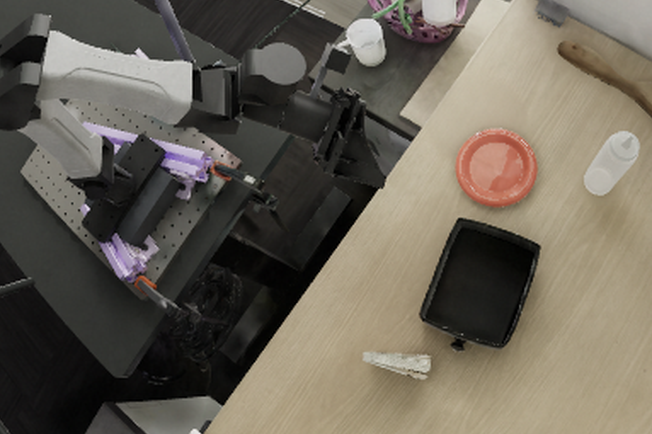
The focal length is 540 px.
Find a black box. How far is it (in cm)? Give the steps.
Position in the image: (477, 268)
Opposite edges: (456, 350), (501, 228)
Apparent span = sqrt((501 - 456)^2 + (350 - 228)^2) = 130 px
Physical span ≈ 19.4 cm
Distance = focal length * physical span / apparent span = 540 * 19.4 / 130 = 80.6 cm
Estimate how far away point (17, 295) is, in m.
1.764
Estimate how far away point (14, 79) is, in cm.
47.4
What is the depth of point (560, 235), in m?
0.829
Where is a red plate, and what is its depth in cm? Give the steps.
Position in the image: (504, 182)
Opposite edges: (467, 139), (524, 196)
Apparent span = sqrt((524 - 467)^2 + (196 - 139)^2) = 81 px
Physical span ≈ 13.4 cm
Distance = focal length * physical span / apparent span = 540 * 13.4 / 81 = 89.3 cm
